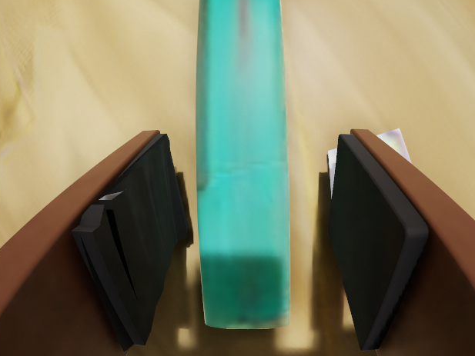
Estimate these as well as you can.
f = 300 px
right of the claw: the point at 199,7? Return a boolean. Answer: False
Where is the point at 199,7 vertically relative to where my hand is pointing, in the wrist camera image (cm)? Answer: up by 4.2
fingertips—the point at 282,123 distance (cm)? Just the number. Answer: 1.6
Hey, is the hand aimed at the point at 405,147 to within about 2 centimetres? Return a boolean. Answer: False
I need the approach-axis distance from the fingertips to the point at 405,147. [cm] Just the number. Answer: 1.4
